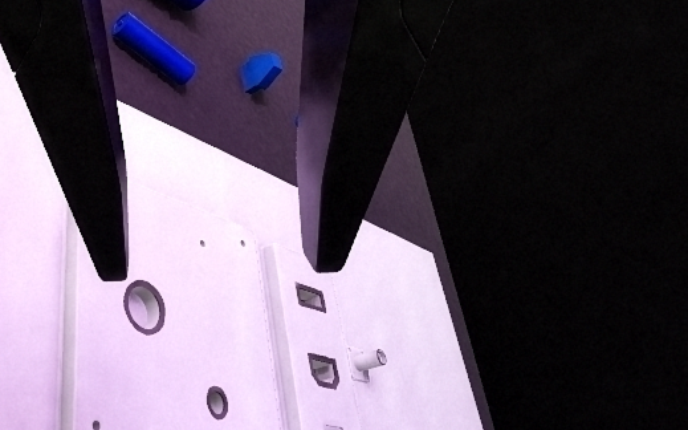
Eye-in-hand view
* **estimated depth of the surface at column 15, row 364:** 215 mm
* **camera-to-thin blue rod at column 163, row 60 distance:** 344 mm
* **sensor-to-surface at column 351, row 124 distance:** 96 mm
* **the surface at column 68, row 67 distance from lens:** 81 mm
* **the surface at column 17, row 321 camera depth:** 221 mm
* **the surface at column 476, row 413 depth value:** 503 mm
* **point-to-point distance the surface at column 15, row 364–the thin blue rod at column 163, row 60:** 185 mm
* **farther target (the surface at column 472, row 364, the surface at column 158, row 406):** The surface at column 472, row 364
